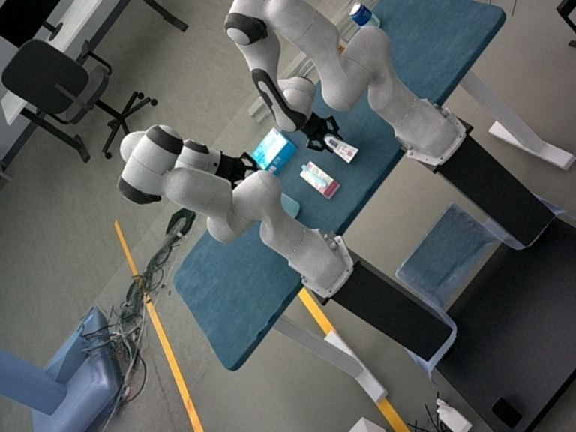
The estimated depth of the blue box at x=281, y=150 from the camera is 3.0 m.
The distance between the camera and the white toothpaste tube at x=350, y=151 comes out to 2.7 m.
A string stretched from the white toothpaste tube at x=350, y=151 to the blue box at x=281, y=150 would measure 0.4 m.
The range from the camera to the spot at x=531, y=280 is 2.8 m.
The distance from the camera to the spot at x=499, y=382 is 2.7 m.
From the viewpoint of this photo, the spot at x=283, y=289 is 2.6 m away.
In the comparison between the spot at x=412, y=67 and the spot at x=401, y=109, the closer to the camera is the spot at x=401, y=109.
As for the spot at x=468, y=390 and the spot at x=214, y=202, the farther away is the spot at x=468, y=390.
